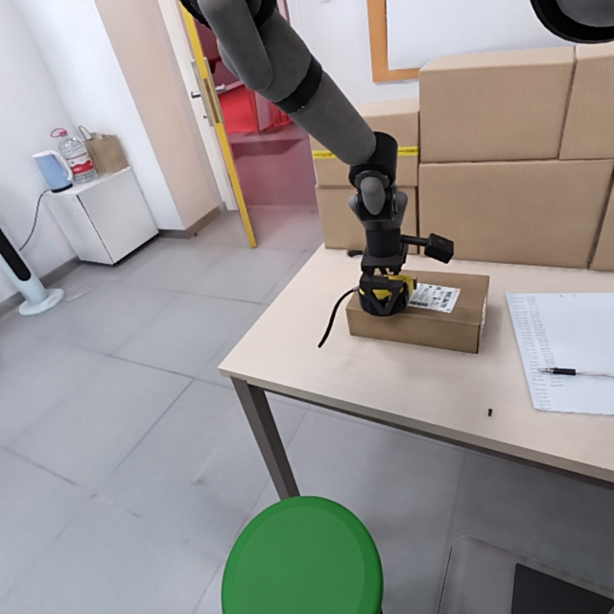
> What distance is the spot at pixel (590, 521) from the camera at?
Looks like 113.4 cm.
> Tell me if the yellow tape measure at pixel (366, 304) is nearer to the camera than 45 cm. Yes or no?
No
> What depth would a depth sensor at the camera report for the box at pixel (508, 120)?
The box at pixel (508, 120) sits about 76.1 cm away.
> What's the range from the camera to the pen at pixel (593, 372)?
Estimated at 63.0 cm.
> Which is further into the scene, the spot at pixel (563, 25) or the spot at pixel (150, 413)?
Probably the spot at pixel (150, 413).
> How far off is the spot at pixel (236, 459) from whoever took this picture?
Maybe 151.0 cm.
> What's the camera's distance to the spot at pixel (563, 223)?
It's about 82.0 cm away.
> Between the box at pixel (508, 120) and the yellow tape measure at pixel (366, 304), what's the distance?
About 44.3 cm.
